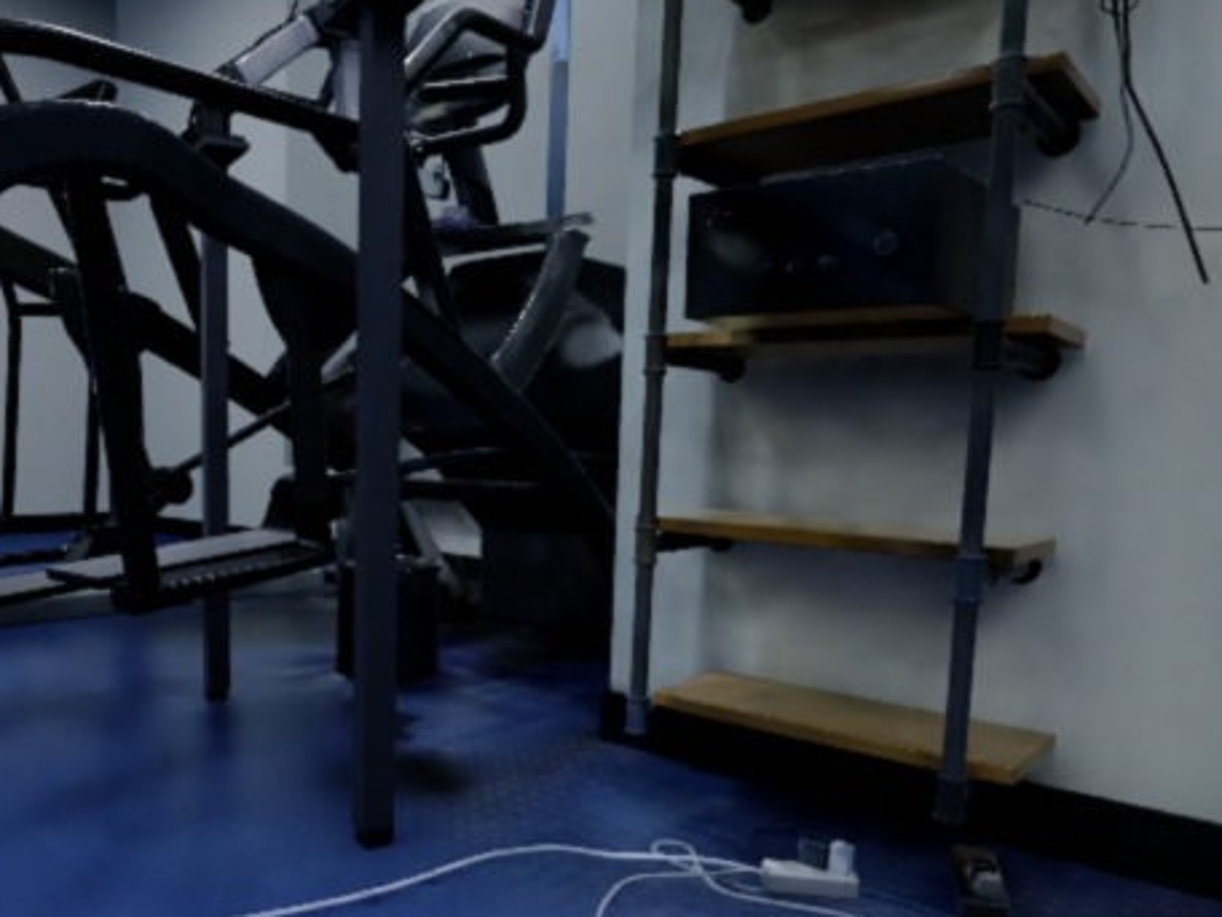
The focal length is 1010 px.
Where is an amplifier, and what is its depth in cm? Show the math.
Pixel: (797, 234)
Opposite edges: (831, 171), (839, 324)
Size in the image = sqrt((839 - 831)**2 + (324 - 171)**2) = 153 px
Real size ~ 17.7 cm
Depth = focal length * real size / size in the image = 1010 * 17.7 / 153 = 116.8 cm
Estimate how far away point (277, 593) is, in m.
3.323
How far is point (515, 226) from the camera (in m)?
2.167
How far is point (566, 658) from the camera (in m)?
2.476
